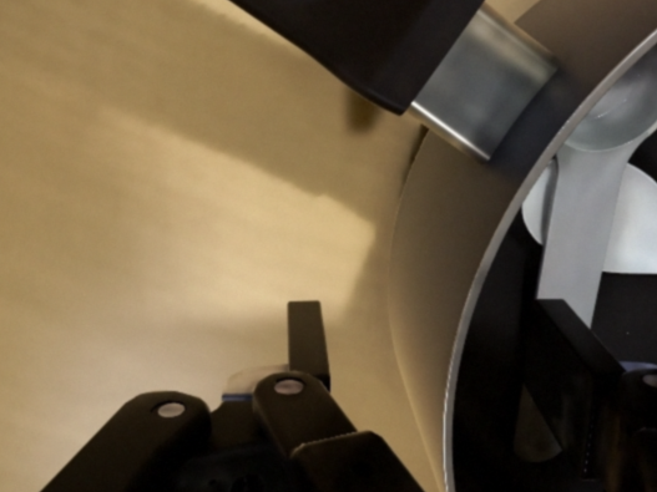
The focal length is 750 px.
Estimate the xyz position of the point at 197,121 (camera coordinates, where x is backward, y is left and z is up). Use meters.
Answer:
(-0.217, 0.038, 0.036)

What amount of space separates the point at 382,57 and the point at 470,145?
26 mm

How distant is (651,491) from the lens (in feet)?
0.295

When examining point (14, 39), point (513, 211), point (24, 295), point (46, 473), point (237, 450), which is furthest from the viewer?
point (46, 473)

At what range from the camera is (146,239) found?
0.745ft

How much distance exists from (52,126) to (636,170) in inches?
6.62

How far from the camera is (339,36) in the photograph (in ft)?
0.461

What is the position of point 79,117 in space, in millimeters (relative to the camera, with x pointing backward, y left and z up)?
(-214, 72, 37)

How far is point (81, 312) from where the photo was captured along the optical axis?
233 millimetres

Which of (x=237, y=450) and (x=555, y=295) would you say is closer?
(x=237, y=450)

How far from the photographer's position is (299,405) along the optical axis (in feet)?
0.373

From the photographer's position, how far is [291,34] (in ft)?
0.452

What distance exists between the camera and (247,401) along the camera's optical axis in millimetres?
127

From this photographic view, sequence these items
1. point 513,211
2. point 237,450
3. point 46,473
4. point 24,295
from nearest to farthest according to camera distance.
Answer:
1. point 237,450
2. point 513,211
3. point 24,295
4. point 46,473

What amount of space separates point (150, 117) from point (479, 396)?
137 mm

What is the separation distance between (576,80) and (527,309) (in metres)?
0.113

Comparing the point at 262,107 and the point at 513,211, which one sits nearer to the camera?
the point at 513,211

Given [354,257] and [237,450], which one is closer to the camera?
[237,450]

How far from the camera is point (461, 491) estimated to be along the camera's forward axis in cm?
21.3

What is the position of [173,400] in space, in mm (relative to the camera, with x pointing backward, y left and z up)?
(-116, 24, -24)

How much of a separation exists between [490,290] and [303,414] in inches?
5.36

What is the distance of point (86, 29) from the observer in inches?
8.15

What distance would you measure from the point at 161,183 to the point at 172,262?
2.5cm
